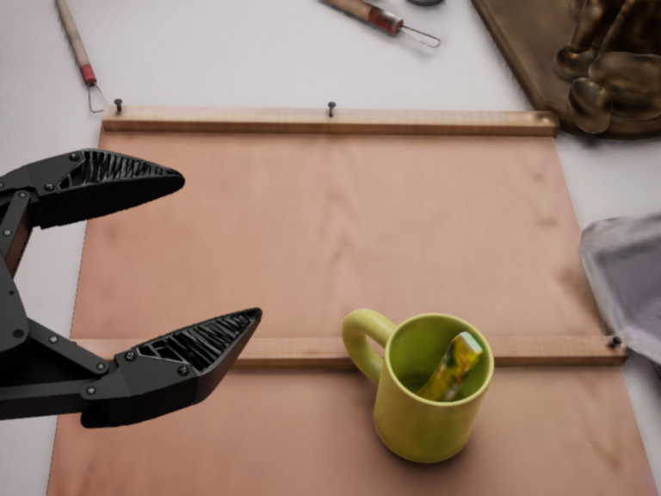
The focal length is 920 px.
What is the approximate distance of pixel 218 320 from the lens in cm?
43.9

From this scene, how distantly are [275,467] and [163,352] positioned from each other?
1.000 feet

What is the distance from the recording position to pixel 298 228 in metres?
0.85

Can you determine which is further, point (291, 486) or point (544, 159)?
point (544, 159)

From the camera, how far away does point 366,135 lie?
3.068ft

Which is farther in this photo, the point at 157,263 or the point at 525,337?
the point at 157,263

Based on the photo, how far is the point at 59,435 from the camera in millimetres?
710

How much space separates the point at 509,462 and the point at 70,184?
416mm

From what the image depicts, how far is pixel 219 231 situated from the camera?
84.6 cm

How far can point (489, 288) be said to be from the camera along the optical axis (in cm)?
82.1

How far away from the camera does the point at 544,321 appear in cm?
80.1

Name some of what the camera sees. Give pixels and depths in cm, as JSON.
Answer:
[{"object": "yellow green mug", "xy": [438, 432], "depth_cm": 66.6}, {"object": "small yellow strip", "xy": [465, 346], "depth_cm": 67.2}]

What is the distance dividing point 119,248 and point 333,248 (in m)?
0.19

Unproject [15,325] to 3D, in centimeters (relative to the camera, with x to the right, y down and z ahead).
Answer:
(-13.6, 3.4, 39.7)

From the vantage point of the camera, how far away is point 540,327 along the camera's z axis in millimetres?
797

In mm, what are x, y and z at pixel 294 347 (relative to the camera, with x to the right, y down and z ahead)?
(-29, 81, 752)

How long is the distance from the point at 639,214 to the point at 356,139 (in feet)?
0.93

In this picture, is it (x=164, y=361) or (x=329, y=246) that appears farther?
(x=329, y=246)
